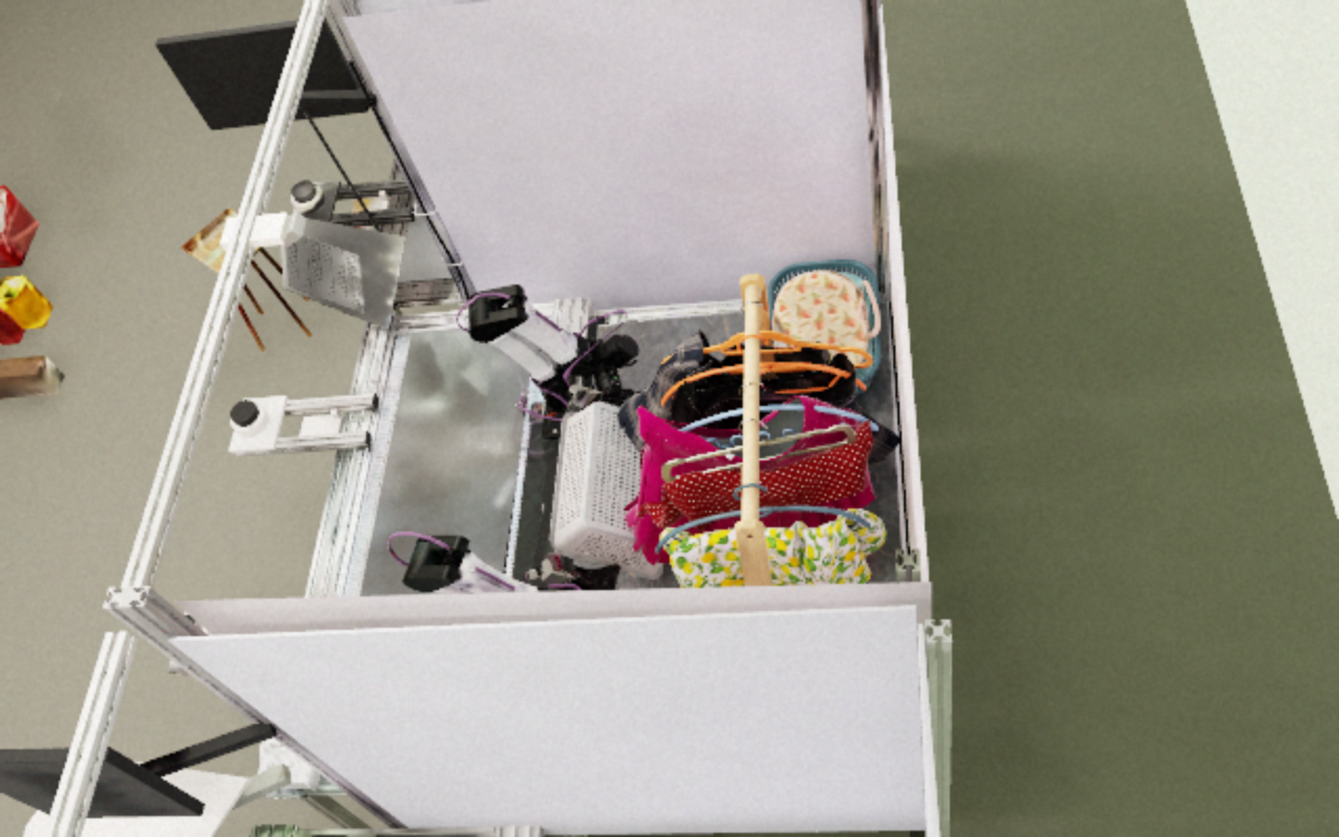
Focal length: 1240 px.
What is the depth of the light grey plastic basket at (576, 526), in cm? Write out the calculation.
Actual span ≈ 33.6 cm
Edges: (577, 412), (608, 564)
Span in pixels = √((608 − 577)² + (564 − 412)²) = 155 px
Distance = focal length × actual span / span in pixels = 1240 × 33.6 / 155 = 268.8 cm
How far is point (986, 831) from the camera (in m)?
2.968
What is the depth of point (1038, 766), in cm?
302.8
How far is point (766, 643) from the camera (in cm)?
161.7
